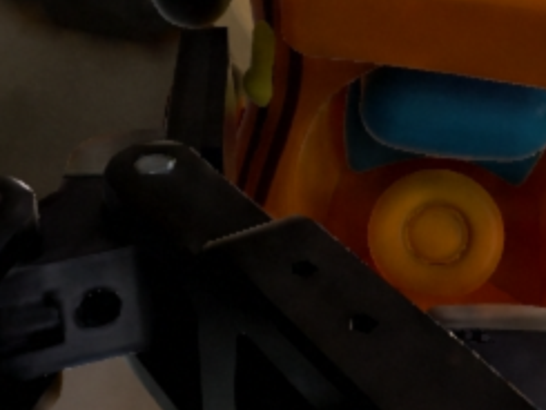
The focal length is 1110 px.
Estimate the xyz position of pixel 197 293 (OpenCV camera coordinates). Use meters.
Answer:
(-0.007, 0.008, 0.106)

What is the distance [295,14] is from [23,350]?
5.1cm

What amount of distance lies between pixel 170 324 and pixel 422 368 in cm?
4.6

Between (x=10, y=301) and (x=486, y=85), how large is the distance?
0.071 m

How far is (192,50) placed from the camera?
15.3 cm

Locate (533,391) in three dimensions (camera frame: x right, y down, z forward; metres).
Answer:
(0.022, 0.016, 0.095)

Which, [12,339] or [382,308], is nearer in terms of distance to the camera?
[382,308]

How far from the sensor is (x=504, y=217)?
0.186m

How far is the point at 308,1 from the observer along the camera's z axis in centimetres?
13.2

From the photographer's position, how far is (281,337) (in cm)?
9.3

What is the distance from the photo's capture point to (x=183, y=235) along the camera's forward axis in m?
0.109

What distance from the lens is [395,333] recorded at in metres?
0.091

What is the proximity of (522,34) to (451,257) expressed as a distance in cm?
5.0

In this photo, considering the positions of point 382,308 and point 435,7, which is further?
point 435,7

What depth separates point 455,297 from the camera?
0.173m

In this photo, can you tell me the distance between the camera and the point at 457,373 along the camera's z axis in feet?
0.284

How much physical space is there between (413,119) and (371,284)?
59mm

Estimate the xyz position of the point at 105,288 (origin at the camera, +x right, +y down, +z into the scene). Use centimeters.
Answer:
(-1.8, 0.9, 12.1)

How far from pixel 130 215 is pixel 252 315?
2.4cm

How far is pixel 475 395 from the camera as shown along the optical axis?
3.33 inches
